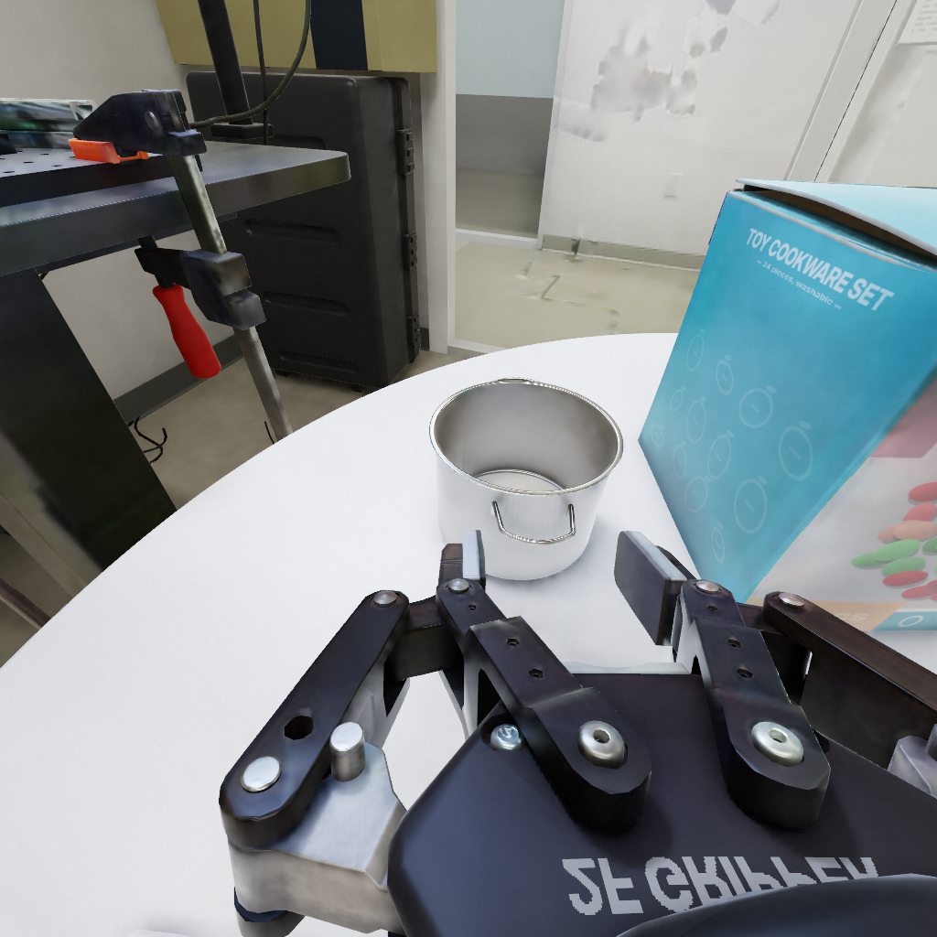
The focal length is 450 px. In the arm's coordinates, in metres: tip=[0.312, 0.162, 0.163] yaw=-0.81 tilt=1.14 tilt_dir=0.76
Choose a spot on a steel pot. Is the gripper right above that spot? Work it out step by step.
Steel pot: at (500, 435)
Spot straight below the gripper: (525, 642)
Offset right in the image ~ -0.007 m
Offset up in the image ~ 0.122 m
Image right, in the arm's axes = (cos(yaw), sin(yaw)) = (cos(-0.81), sin(-0.81)) = (0.689, -0.724)
Image up, in the arm's axes = (-sin(yaw), cos(yaw)) = (0.724, 0.689)
Move = offset right * image right + offset up * image up = -0.007 * (0.689, -0.724) + 0.122 * (0.724, 0.689) = (0.084, 0.089) m
Goal = tip + move = (0.312, 0.162) + (0.084, 0.089) = (0.396, 0.251) m
Length of the move = sqrt(0.084**2 + 0.089**2) = 0.122 m
Lined up (within 0.02 m)? 0.122 >= 0.02, so no
